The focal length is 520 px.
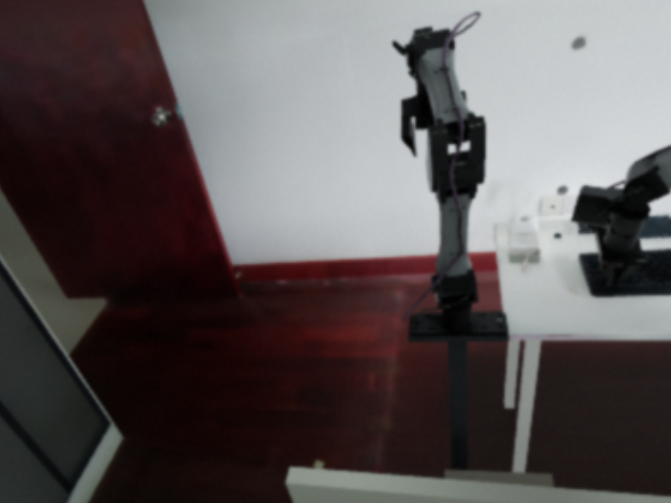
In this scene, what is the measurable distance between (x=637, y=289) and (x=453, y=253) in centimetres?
44.9

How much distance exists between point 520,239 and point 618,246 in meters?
0.268

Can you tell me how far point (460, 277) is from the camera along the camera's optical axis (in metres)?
1.087

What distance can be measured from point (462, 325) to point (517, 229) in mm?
390

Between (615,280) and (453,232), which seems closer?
(453,232)

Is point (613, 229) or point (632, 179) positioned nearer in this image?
point (632, 179)

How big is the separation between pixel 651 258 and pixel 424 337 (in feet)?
1.822

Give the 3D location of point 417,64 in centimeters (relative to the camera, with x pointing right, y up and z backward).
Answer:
(16.3, 34.3, -103.2)

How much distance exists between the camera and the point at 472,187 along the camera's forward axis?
959mm

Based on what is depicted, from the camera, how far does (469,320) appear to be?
113.9 cm

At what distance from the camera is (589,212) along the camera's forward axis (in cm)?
107.9

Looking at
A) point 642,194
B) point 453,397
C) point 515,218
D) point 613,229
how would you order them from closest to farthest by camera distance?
point 642,194 < point 613,229 < point 453,397 < point 515,218

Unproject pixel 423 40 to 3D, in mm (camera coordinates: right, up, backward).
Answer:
(170, 382, -1023)

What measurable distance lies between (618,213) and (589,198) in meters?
0.060

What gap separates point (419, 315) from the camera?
1211mm

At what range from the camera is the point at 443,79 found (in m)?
0.966

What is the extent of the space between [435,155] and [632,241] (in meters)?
0.484

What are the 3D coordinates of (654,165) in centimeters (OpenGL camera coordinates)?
(57.3, 14.5, -98.5)

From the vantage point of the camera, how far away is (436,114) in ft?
3.070

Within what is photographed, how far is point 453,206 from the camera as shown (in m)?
0.986

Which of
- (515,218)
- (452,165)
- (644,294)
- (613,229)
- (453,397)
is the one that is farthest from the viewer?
(515,218)

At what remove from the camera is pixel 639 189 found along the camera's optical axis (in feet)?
3.245

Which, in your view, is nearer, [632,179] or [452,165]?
[452,165]
